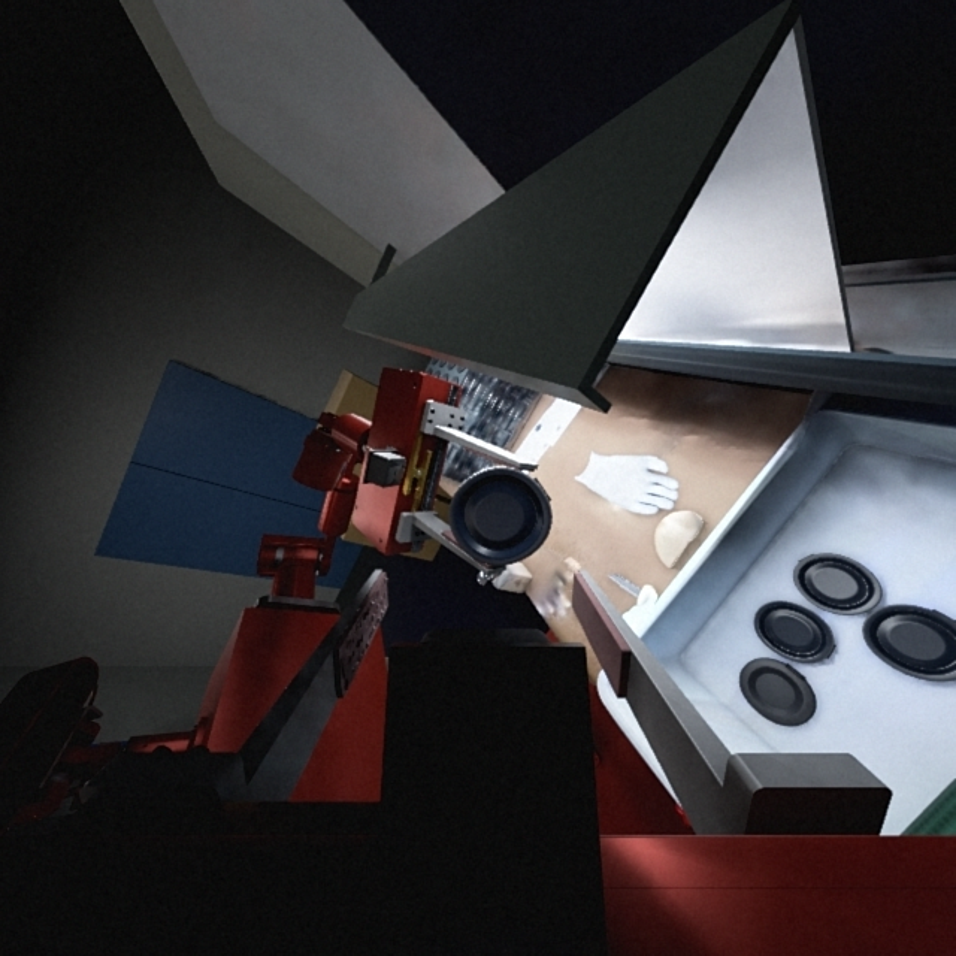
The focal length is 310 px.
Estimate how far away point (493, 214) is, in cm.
17.4
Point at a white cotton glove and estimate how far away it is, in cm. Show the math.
Pixel: (604, 474)
Opposite edges: (575, 479), (678, 487)
Size in pixels = sqrt((678 - 575)^2 + (487 - 479)^2) = 103 px
Actual size ≈ 20.1 cm
Depth = focal length * actual size / size in pixels = 310 * 20.1 / 103 = 60.5 cm
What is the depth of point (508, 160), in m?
0.375
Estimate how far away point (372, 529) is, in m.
0.297
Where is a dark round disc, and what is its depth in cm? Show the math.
Pixel: (934, 646)
Opposite edges: (908, 605), (908, 674)
Size in pixels = 674 - 605 = 69 px
Actual size ≈ 6.6 cm
Depth = focal length * actual size / size in pixels = 310 * 6.6 / 69 = 29.7 cm
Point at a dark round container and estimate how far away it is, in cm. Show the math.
Pixel: (493, 522)
Opposite edges: (458, 544), (543, 487)
Size in pixels = sqrt((543 - 458)^2 + (544 - 487)^2) = 102 px
Actual size ≈ 6.8 cm
Depth = focal length * actual size / size in pixels = 310 * 6.8 / 102 = 20.7 cm
